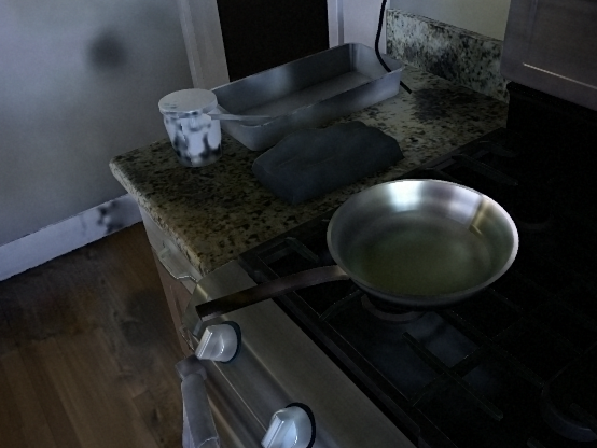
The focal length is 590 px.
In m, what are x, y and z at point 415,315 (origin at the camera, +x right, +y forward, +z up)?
(0.136, 0.685, -0.106)

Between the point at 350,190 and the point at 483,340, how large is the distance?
35.7 centimetres

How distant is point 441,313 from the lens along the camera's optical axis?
0.64 meters

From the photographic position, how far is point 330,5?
137.4 cm

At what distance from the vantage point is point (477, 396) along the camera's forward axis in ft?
1.78

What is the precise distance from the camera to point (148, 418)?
1674mm

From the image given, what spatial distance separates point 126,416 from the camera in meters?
1.69

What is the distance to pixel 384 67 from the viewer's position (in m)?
1.13

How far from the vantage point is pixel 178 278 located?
920 mm

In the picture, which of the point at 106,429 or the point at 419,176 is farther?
the point at 106,429

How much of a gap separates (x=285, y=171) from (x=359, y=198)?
0.19 m

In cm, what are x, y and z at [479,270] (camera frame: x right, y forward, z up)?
(20.6, 67.1, -5.3)

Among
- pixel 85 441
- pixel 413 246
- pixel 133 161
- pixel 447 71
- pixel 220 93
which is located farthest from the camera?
pixel 85 441

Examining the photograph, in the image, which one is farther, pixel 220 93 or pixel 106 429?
pixel 106 429

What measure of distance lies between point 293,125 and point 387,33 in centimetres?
39.4

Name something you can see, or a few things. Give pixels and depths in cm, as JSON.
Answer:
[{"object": "stove knob", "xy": [285, 421], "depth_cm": 54.9}, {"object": "folded tea towel", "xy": [306, 165], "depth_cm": 89.6}, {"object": "dish towel", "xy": [202, 427], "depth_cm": 67.2}, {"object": "silver pan", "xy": [382, 223], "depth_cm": 74.5}, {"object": "jar", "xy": [192, 143], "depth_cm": 94.8}]

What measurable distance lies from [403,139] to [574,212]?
331mm

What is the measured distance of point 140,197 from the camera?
93.5cm
